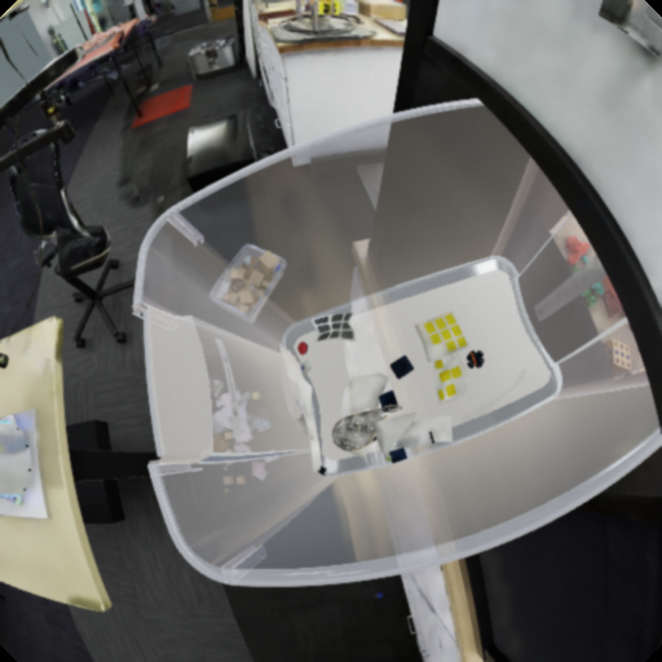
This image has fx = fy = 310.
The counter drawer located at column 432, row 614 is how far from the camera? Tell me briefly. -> Somewhere near 472 mm.
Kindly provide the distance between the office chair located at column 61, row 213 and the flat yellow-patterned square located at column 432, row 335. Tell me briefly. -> approx 1334 mm
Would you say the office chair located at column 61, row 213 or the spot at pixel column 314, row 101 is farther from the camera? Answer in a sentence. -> The spot at pixel column 314, row 101 is the more distant one.
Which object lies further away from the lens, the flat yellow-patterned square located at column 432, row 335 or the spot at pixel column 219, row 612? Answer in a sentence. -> The spot at pixel column 219, row 612 lies farther out.
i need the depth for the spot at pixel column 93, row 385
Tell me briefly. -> Around 1297 mm.
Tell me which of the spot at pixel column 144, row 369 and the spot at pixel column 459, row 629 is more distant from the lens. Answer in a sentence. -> The spot at pixel column 144, row 369 is the more distant one.
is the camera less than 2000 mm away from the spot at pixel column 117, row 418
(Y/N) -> Y.
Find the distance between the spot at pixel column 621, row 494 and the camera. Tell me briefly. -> Maybe 103 mm.
